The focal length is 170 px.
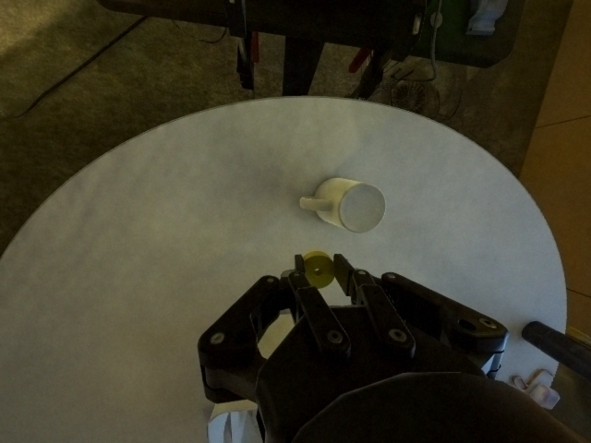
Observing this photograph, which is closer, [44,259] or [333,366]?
[333,366]

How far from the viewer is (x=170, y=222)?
0.983 ft

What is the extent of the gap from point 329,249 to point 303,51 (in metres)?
0.43

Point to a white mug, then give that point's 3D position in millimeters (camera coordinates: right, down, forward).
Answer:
[348,202], at (66, -24, 215)

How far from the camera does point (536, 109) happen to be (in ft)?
3.46

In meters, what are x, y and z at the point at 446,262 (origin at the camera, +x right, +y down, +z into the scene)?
(0.323, 0.088, 0.370)

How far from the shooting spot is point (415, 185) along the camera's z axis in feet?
1.07

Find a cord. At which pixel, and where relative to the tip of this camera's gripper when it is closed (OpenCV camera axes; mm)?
[404, 79], offset (195, -321, 172)

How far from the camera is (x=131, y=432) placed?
38.6 cm

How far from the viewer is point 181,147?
27.7 cm

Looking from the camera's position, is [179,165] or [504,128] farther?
[504,128]

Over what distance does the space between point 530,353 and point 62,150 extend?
1972 millimetres

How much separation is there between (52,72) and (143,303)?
1.29 meters

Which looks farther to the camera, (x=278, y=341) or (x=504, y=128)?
(x=504, y=128)

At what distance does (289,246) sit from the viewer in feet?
1.08

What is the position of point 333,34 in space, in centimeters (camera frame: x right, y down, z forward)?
(5.5, -27.1, 25.0)

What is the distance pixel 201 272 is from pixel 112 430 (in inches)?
17.04

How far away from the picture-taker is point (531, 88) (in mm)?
1026

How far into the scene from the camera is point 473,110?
3.351ft
